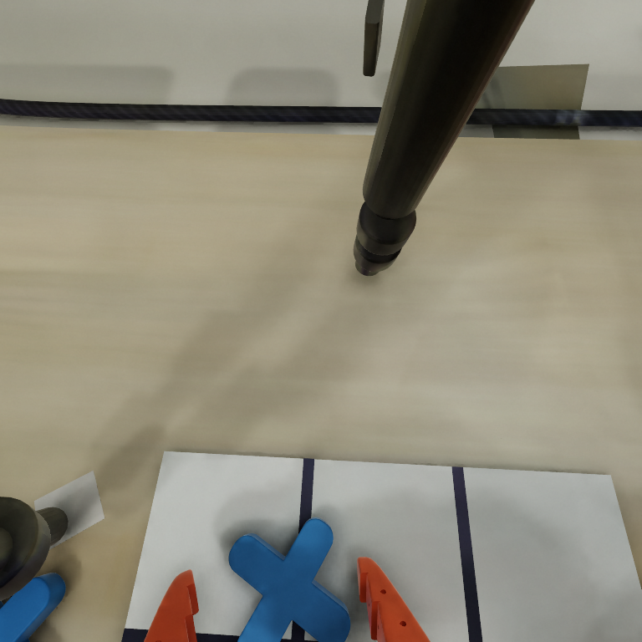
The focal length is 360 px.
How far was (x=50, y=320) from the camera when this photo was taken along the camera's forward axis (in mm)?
178

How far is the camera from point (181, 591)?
0.346 feet

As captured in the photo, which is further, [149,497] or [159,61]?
[159,61]

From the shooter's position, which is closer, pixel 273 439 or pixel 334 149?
pixel 273 439

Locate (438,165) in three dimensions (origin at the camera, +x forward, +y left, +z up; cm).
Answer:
(10.3, -3.3, 4.4)

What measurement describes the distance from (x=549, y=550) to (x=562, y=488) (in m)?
0.023

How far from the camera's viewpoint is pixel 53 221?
0.673 ft

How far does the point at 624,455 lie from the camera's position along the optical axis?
15.0 centimetres

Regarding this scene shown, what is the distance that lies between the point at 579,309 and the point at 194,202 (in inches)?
8.44

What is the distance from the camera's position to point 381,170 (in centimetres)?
10.7

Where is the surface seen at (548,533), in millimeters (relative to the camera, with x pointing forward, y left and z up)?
(135, -86, -80)

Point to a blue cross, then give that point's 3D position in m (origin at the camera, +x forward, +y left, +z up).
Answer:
(298, 585), at (0.122, 0.008, -0.089)

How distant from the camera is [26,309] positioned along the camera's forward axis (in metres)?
0.181

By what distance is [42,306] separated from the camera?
0.181 metres

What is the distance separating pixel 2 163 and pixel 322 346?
0.771 ft

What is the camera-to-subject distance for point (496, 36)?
6.1 centimetres

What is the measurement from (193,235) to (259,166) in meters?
0.062
